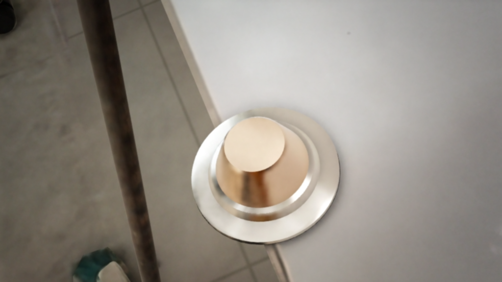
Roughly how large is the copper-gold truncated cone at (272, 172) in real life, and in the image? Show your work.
Actual size ≈ 4.5 cm
Edges: (196, 203), (335, 148)
Size in pixels = √((335 − 196)² + (203 − 148)²) = 149 px
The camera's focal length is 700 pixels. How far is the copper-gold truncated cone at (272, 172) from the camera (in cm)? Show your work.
Distance from the camera = focal length × actual size ÷ size in pixels = 700 × 4.5 ÷ 149 = 21.1 cm
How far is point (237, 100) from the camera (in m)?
0.230
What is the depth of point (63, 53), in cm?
121.2
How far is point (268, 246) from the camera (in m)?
0.204
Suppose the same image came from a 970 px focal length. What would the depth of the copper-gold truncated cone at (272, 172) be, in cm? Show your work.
Distance from the camera = focal length × actual size ÷ size in pixels = 970 × 4.5 ÷ 149 = 29.3 cm
